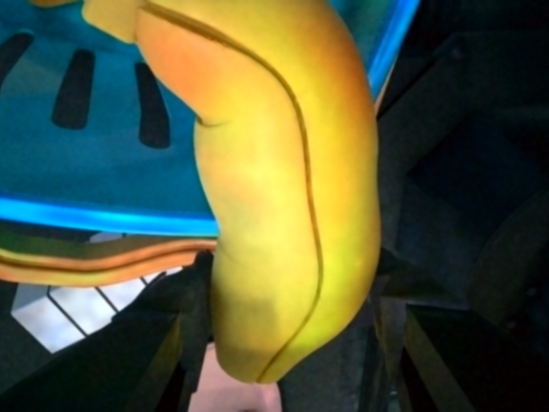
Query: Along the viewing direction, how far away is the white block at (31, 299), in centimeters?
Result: About 28.0 centimeters.
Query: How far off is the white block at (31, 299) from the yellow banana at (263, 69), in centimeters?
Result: About 25.1 centimeters.
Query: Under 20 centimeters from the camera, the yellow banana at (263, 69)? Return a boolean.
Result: True
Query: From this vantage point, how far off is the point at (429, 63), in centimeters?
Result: About 25.8 centimeters.
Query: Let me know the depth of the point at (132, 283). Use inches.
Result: About 11.3 inches.
